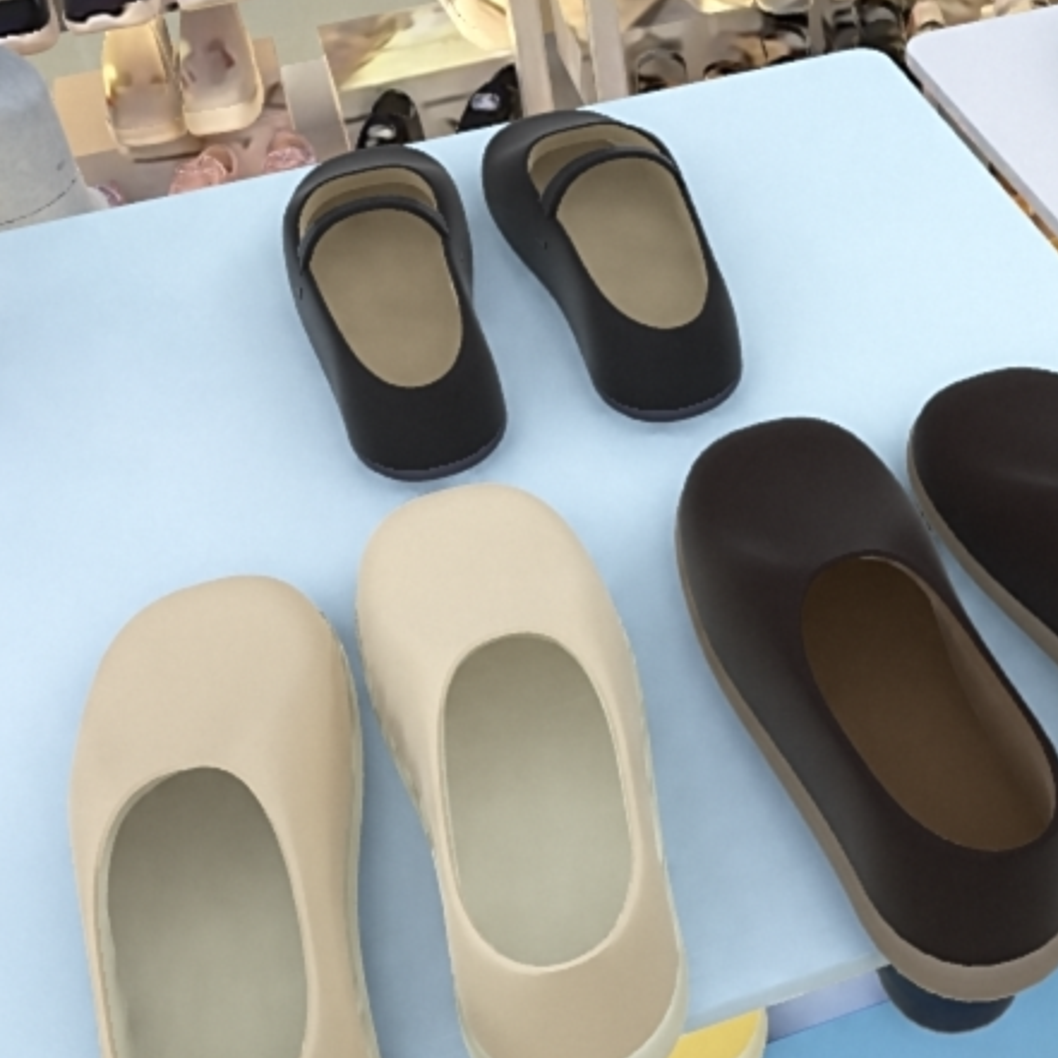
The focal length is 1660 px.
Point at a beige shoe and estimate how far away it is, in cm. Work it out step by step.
Location: (209, 94)
Edge pixels: (180, 74), (256, 63)
Span in pixels = sqrt((256 - 180)^2 + (74 - 63)^2) = 77 px
True span: about 9.0 cm
Distance from the camera = focal length * true span / span in pixels = 1660 * 9.0 / 77 = 194.0 cm
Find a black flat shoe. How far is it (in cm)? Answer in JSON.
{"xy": [644, 337], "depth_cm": 62.9}
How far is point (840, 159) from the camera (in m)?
0.800
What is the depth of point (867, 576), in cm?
56.7
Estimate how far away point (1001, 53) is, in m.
0.874
